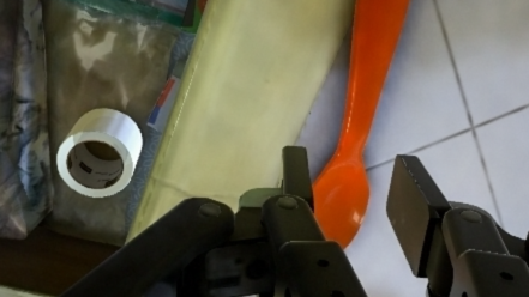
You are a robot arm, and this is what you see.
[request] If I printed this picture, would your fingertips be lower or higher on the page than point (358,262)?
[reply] Higher
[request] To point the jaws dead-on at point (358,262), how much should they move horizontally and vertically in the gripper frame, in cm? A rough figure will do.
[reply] Right by 2 centimetres / down by 9 centimetres
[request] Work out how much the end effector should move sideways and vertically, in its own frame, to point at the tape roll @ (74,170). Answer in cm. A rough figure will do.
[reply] Left by 18 centimetres / down by 10 centimetres
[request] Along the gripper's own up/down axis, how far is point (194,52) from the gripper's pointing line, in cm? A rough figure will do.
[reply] Up by 3 centimetres
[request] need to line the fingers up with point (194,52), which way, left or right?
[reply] Left
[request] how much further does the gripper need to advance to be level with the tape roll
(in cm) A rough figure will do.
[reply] 22 centimetres
